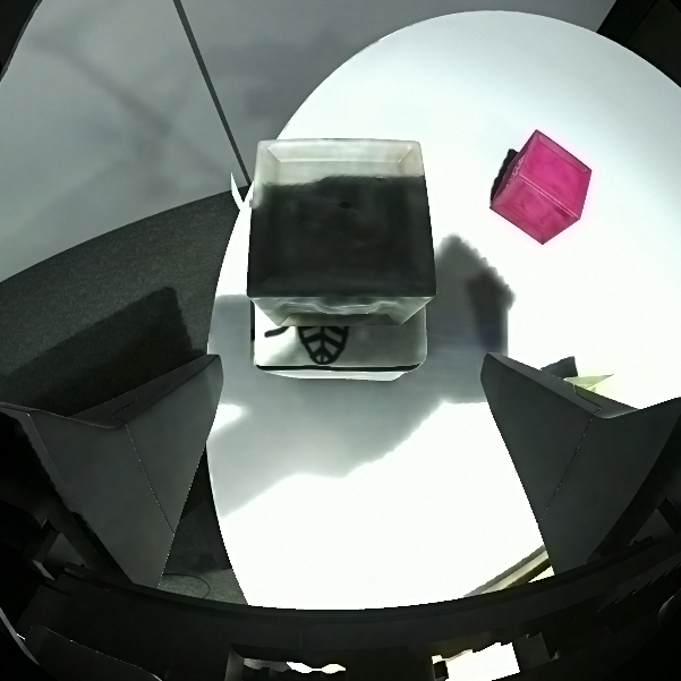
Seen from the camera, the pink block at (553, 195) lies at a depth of 7.5 in.
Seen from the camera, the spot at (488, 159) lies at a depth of 9.9 in.
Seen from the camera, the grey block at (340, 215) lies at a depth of 4.0 in.
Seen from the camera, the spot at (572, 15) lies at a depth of 18.3 in.
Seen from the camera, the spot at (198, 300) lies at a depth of 38.5 in.
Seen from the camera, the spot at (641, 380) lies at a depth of 9.2 in.
